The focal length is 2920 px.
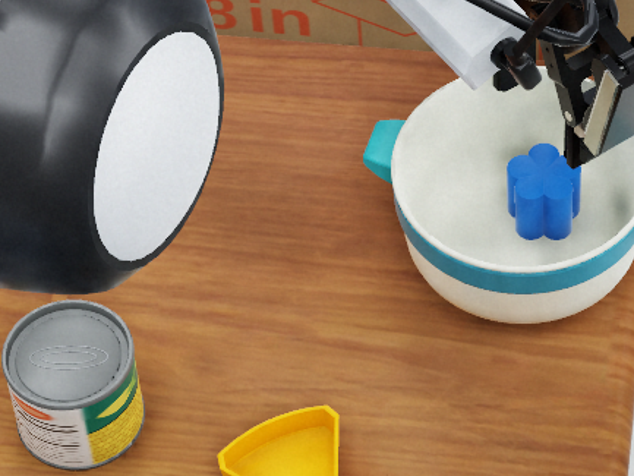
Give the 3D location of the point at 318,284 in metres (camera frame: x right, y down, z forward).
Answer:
(0.001, 0.024, 1.506)

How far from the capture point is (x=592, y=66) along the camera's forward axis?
53.31 inches

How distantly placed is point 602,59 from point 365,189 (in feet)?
0.764

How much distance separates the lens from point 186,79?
32.24 inches

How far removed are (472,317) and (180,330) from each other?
0.488 ft

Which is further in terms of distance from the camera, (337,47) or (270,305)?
(337,47)

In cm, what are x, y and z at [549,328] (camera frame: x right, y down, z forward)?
(11.8, 4.6, 148.1)

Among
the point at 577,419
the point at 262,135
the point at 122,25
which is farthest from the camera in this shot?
the point at 262,135

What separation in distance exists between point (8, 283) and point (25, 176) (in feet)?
0.155

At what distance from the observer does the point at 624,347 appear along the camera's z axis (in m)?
1.473

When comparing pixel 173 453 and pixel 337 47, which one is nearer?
pixel 173 453

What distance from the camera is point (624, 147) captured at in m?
1.500

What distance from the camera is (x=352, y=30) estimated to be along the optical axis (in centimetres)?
160.5

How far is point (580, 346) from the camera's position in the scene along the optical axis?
4.835ft

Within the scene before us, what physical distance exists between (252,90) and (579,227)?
0.201 metres

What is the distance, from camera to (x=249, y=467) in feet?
4.709

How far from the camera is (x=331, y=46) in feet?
5.264
